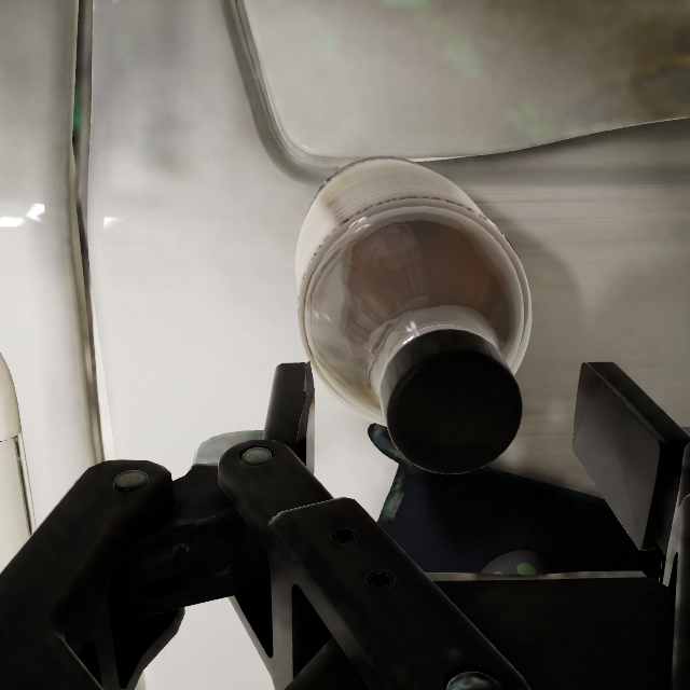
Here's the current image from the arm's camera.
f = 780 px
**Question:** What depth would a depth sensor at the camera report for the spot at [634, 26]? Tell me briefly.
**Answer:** Roughly 352 mm from the viewpoint.

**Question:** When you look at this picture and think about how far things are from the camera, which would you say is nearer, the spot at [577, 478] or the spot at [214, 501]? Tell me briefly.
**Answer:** That's the spot at [214, 501].

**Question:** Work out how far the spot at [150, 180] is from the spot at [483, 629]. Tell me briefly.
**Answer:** Estimated: 281 mm.

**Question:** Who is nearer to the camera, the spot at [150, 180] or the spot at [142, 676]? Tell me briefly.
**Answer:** The spot at [150, 180] is closer.

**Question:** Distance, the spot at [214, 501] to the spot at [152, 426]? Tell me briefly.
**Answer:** 255 mm or so.

